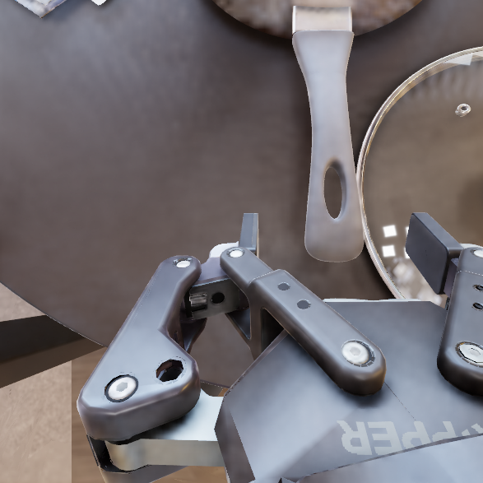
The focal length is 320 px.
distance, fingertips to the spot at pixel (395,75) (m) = 0.201
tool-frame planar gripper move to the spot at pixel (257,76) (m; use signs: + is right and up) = [-0.043, +0.067]
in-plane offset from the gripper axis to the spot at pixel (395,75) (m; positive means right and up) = [+0.082, +0.067]
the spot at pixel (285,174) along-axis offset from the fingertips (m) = 0.117
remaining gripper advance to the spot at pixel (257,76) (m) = 0.173
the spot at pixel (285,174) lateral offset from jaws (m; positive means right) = -0.017
